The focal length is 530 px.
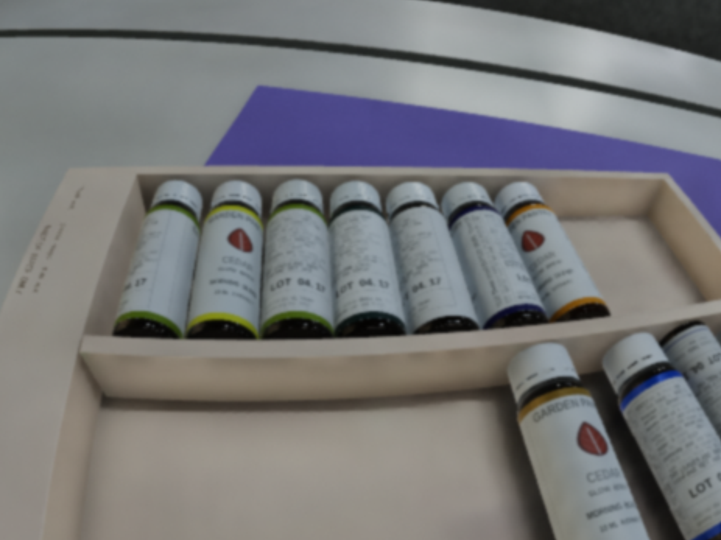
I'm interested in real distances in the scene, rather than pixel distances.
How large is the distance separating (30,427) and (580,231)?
0.760 feet

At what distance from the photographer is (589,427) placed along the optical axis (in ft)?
0.444

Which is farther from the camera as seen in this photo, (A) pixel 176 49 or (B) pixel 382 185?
(A) pixel 176 49

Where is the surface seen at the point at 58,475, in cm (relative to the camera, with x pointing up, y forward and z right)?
(-5.6, 12.2, -8.2)

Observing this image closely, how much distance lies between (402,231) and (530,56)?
0.973 ft

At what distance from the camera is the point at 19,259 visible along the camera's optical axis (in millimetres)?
208

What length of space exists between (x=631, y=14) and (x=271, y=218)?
20.26 inches

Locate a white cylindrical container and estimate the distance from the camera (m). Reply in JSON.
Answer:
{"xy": [304, 263], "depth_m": 0.178}

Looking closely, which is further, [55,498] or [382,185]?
[382,185]

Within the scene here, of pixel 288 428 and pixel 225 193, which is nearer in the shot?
pixel 288 428

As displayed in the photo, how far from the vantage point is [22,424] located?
0.414 feet

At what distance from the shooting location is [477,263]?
0.187 meters

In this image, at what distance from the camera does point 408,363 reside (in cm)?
15.8

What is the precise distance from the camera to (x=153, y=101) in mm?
311

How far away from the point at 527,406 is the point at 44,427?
137mm

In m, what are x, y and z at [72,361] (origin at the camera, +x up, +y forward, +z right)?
(-0.029, 0.143, -0.086)

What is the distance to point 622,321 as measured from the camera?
163mm

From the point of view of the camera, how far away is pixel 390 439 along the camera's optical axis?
159 mm
